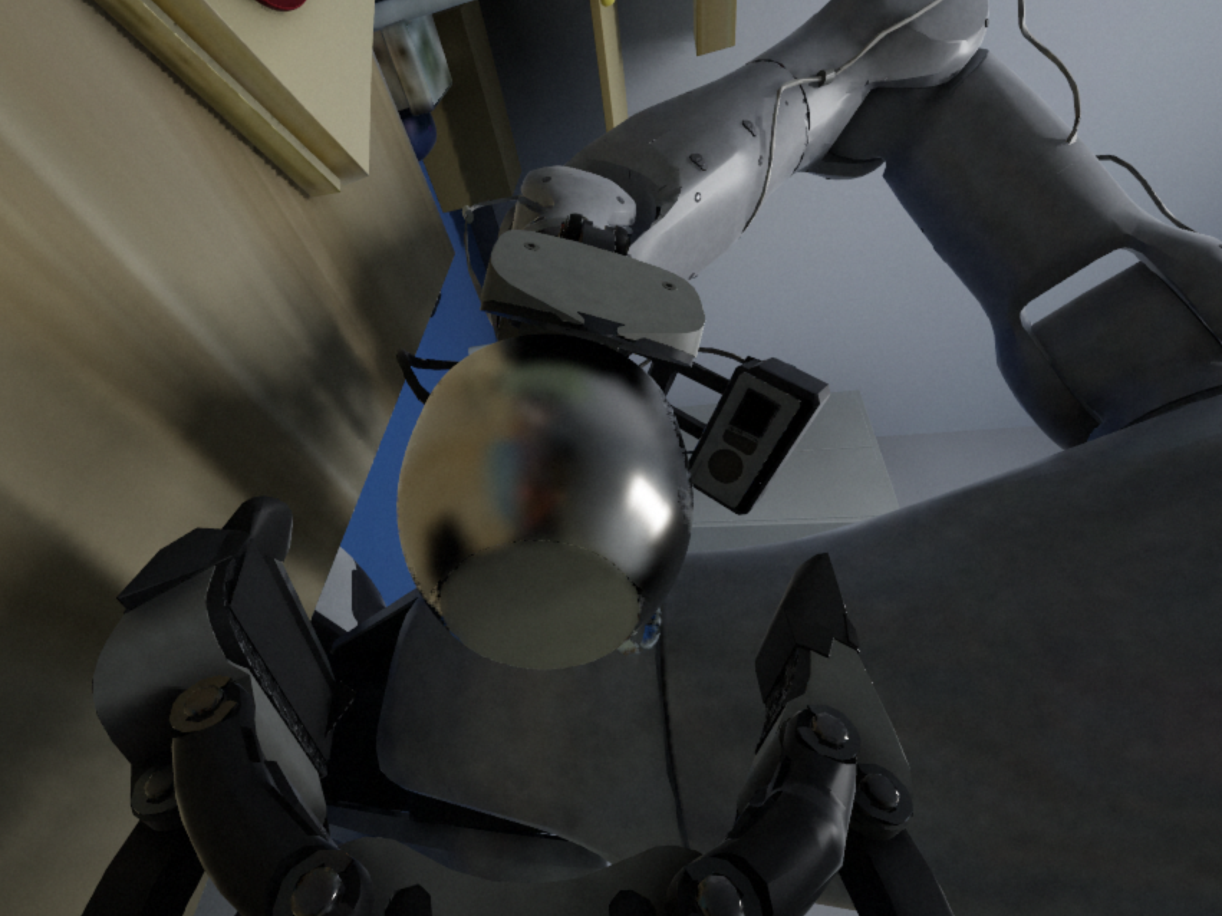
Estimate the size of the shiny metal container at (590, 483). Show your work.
Real size ~ 8.1 cm
Edges: (544, 334), (544, 668)
Size in pixels = 668 - 334 = 334 px
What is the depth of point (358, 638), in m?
0.635
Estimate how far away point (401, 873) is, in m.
0.061
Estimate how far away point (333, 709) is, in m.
0.120
